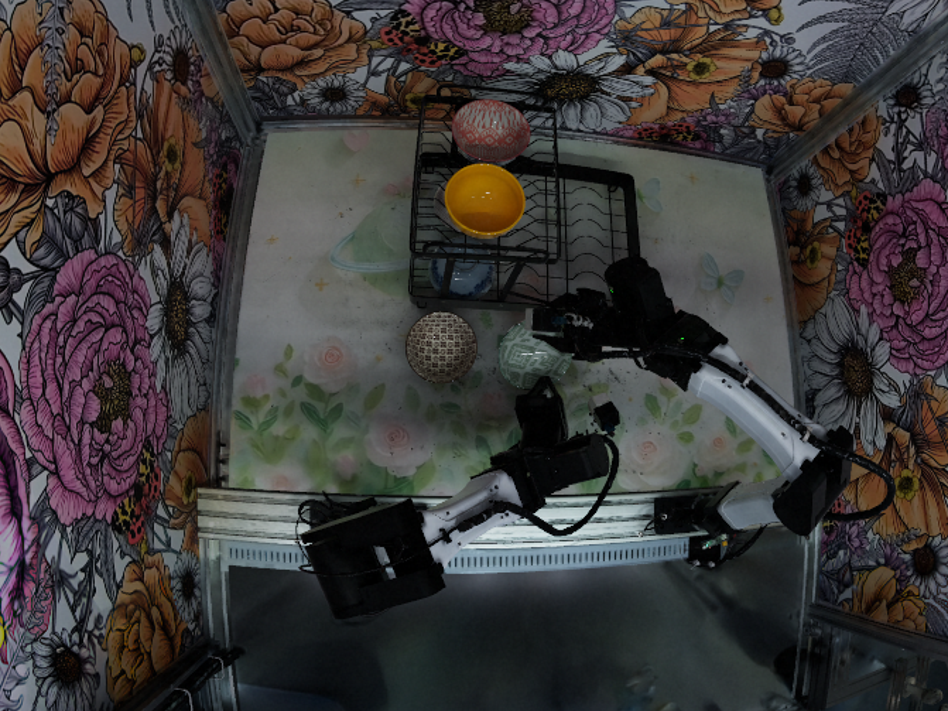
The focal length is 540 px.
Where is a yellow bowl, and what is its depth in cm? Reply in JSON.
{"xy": [469, 200], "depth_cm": 75.5}
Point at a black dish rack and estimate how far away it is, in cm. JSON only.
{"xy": [611, 177], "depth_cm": 97.5}
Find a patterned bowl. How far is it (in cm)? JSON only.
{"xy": [488, 134], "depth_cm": 78.2}
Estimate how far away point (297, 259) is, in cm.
92.0
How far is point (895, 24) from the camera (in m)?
0.604
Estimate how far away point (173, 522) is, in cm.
72.4
